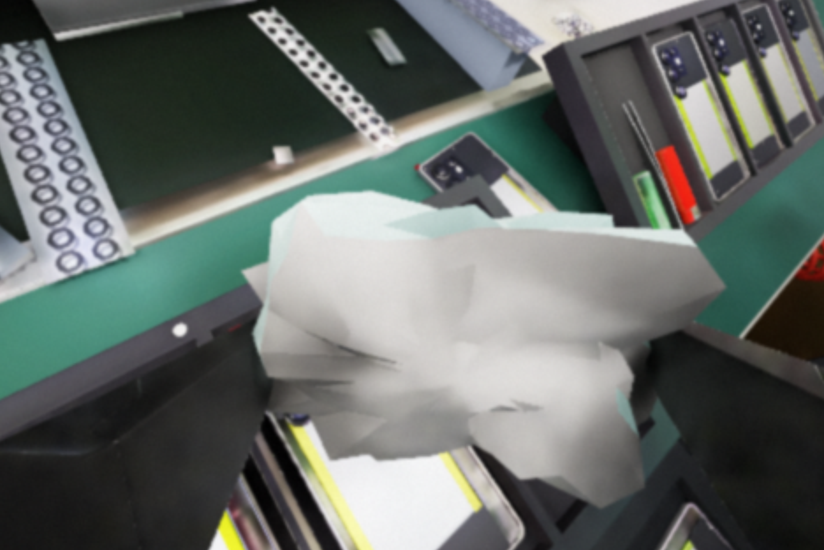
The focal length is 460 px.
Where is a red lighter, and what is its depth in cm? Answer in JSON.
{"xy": [668, 152], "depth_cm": 41.9}
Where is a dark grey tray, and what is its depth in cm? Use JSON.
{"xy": [580, 71], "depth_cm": 37.6}
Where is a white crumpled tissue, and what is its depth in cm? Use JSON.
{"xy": [442, 307], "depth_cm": 8.9}
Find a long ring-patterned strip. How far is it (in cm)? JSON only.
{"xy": [39, 173], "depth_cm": 29.4}
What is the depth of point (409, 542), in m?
0.21
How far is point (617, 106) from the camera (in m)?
0.41
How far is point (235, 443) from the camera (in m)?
0.09
